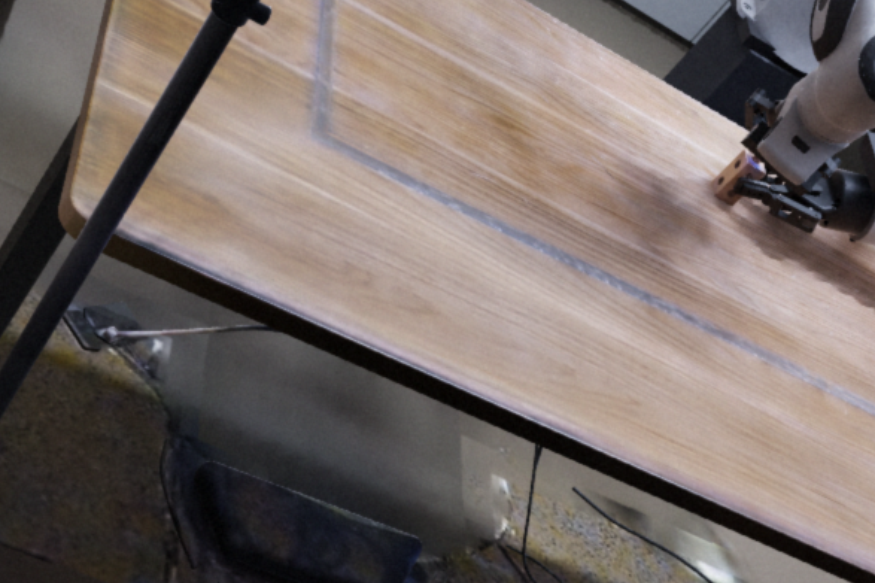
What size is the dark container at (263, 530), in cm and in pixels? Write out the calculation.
Physical size: about 34.9 cm
Edge pixels: (201, 502), (406, 578)
Size in pixels = sqrt((406 - 201)^2 + (578 - 502)^2) = 219 px
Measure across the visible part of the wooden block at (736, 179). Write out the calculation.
Physical size: about 6.3 cm
Edge pixels: (718, 198), (754, 162)
Size in pixels = sqrt((754 - 718)^2 + (198 - 162)^2) = 51 px
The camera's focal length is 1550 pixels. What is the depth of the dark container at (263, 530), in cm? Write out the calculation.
Distance from the camera = focal length * physical size / size in pixels = 1550 * 34.9 / 219 = 247.0 cm
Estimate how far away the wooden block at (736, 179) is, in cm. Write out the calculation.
Distance from the camera = focal length * physical size / size in pixels = 1550 * 6.3 / 51 = 191.5 cm
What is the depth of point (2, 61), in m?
2.713
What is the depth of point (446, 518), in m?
2.647
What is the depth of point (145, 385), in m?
2.436
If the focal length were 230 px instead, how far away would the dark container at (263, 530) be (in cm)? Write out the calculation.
Distance from the camera = focal length * physical size / size in pixels = 230 * 34.9 / 219 = 36.7 cm
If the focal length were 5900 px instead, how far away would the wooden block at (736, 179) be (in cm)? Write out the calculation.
Distance from the camera = focal length * physical size / size in pixels = 5900 * 6.3 / 51 = 728.8 cm
